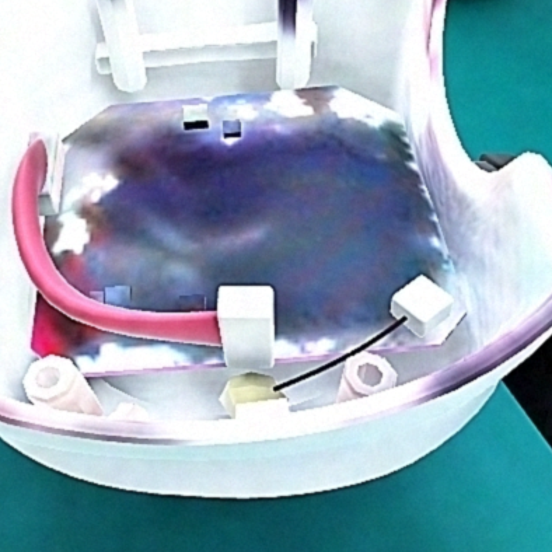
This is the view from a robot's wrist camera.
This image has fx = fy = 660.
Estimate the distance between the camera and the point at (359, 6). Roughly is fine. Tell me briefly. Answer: About 10 cm from the camera.
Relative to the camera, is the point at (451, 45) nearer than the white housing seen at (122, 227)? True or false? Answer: False
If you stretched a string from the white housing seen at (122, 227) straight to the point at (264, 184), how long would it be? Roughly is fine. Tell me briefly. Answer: Roughly 2 cm in a straight line.
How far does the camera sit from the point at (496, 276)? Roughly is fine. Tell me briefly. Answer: 8 cm, roughly.
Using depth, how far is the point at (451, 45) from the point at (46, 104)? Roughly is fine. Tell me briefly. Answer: About 16 cm.
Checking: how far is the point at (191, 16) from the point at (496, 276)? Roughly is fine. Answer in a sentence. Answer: It's about 7 cm.
